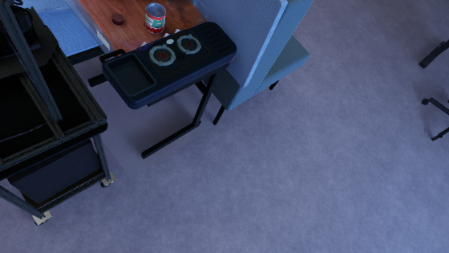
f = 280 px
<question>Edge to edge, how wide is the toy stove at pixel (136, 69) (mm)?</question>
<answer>185mm</answer>
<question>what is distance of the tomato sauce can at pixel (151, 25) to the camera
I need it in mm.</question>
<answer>1003mm</answer>
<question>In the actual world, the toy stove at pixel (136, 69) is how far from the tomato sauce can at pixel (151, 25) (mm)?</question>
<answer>186mm</answer>
